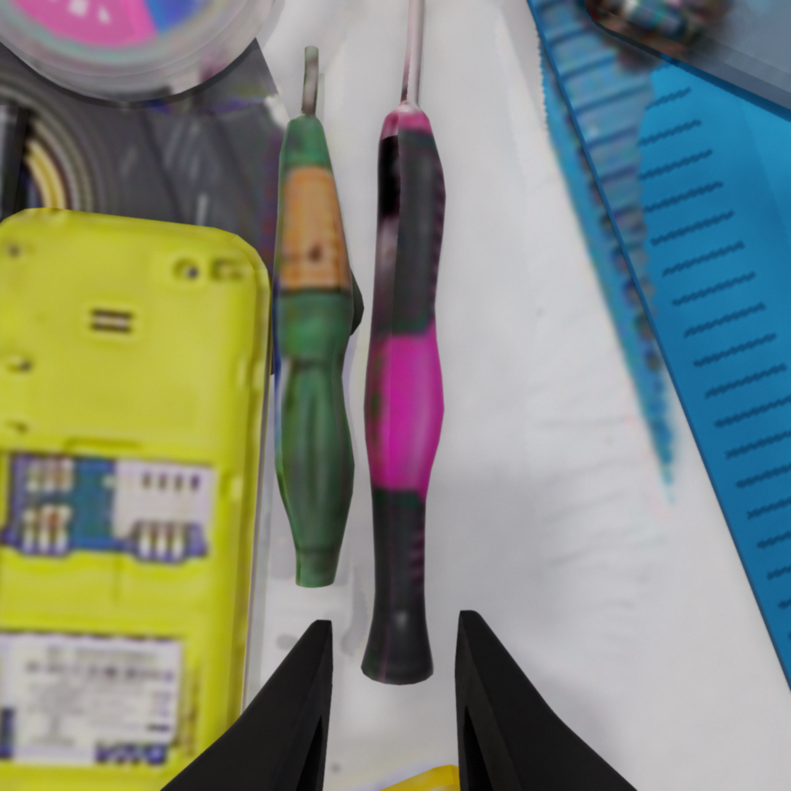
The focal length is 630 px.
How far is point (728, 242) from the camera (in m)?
0.116
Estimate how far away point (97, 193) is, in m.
0.117
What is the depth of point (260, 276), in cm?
10.7
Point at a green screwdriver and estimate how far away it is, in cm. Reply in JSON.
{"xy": [307, 381], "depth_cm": 10.5}
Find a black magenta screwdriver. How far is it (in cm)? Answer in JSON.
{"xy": [393, 376], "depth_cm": 10.6}
